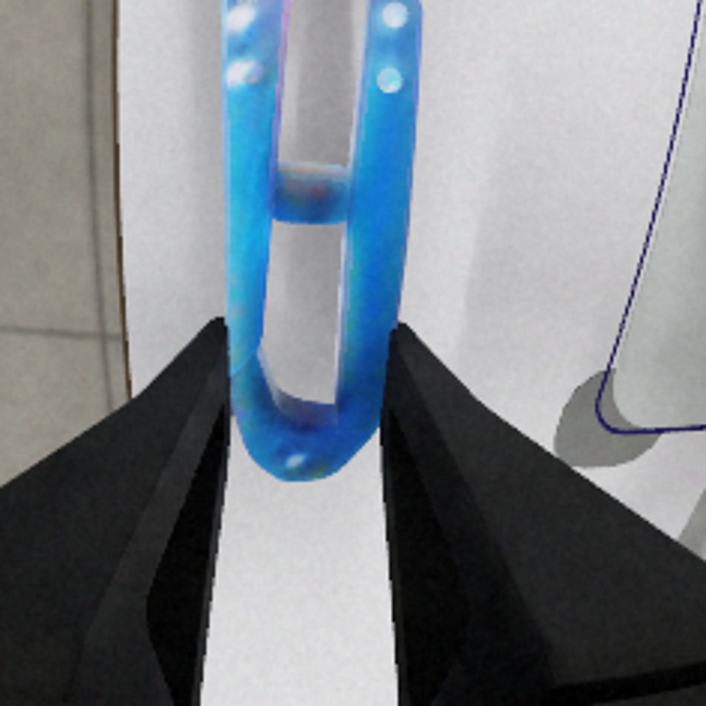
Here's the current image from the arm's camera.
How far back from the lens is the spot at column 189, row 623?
It's roughly 93 mm from the lens.
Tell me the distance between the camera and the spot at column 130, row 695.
It's roughly 56 mm from the lens.
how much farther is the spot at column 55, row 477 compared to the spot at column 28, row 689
It's 22 mm deeper.
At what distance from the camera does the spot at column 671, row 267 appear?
About 144 mm from the camera.
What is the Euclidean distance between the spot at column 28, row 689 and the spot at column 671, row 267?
My estimate is 144 mm.
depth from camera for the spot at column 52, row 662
Around 41 mm.
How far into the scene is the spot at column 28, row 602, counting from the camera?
I'd estimate 45 mm.
